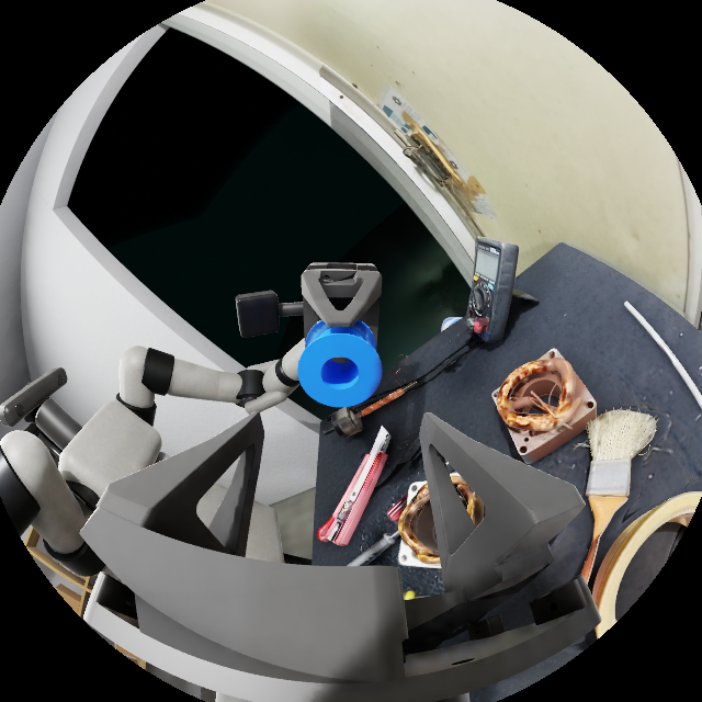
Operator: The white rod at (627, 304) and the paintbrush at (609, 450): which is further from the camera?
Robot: The white rod.
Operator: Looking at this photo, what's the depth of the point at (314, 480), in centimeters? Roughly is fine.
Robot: 146 cm.
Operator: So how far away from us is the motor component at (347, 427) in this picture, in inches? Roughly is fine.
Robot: 14 in.
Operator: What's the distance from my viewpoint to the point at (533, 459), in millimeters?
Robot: 169 mm.
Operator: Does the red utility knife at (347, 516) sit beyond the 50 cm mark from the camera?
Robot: No.
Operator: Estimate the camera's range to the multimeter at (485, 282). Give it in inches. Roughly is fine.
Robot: 11 in.
